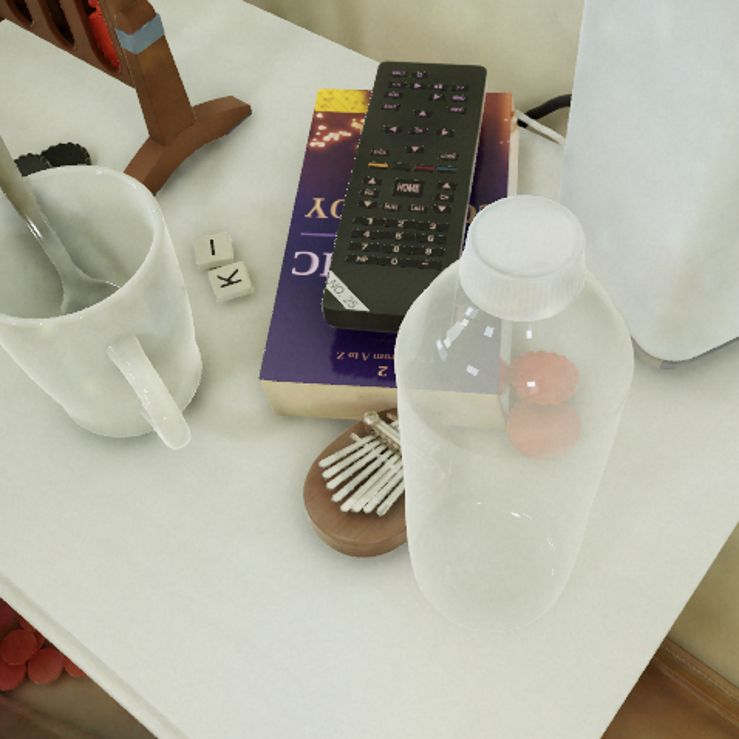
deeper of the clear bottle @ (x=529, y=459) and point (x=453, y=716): point (x=453, y=716)
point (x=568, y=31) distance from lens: 50.6 cm
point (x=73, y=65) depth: 56.9 cm
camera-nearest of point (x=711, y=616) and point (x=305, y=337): point (x=305, y=337)
